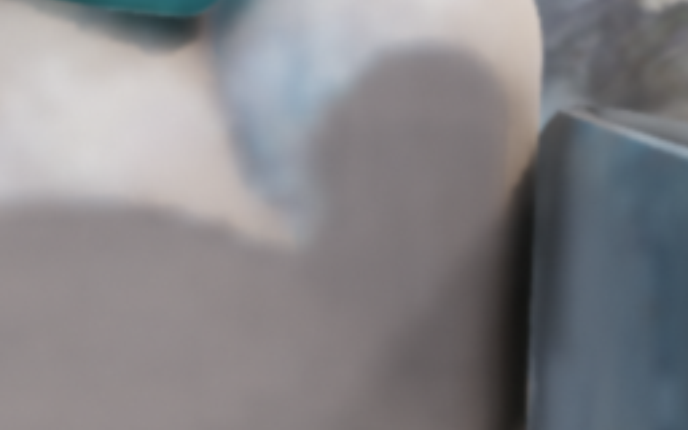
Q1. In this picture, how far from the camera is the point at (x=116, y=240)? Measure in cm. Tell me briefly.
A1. Maybe 6.6 cm.

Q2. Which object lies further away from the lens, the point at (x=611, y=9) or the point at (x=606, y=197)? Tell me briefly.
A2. The point at (x=611, y=9) lies farther out.

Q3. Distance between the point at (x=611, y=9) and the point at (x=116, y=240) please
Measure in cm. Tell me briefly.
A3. Straight line: 11.0 cm.

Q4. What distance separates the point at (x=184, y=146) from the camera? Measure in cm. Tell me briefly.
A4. It's 6.6 cm away.

